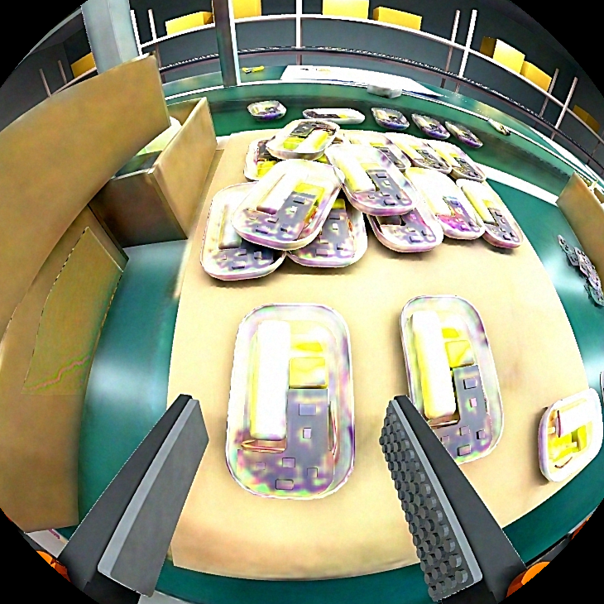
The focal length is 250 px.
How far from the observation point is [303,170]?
15.9cm

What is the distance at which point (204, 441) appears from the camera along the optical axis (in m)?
0.075

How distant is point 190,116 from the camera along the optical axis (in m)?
0.157

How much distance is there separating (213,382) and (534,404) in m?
0.189

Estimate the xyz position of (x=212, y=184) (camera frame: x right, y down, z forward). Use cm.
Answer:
(-7.8, -10.2, 19.3)

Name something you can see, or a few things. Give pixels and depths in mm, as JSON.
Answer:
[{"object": "white sheet", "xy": [396, 81], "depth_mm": 556}, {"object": "cardboard box", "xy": [77, 130], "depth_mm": 69}, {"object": "casing", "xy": [451, 357], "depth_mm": 108}]

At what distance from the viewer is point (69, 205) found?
8.3 centimetres

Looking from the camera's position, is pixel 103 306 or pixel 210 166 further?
pixel 210 166

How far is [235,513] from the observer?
0.081 metres

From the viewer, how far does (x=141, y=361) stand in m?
0.120

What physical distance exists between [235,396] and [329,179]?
6.01 inches

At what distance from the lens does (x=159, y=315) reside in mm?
134

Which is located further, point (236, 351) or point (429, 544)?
point (236, 351)

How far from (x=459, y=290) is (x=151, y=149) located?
0.297 metres

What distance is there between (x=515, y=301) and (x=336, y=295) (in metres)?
0.136

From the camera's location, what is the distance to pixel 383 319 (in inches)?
5.12

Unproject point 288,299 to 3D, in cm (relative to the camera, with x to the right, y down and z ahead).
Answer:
(-0.7, -0.1, 13.6)

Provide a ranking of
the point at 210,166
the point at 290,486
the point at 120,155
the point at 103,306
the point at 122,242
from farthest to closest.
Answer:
1. the point at 210,166
2. the point at 122,242
3. the point at 103,306
4. the point at 120,155
5. the point at 290,486
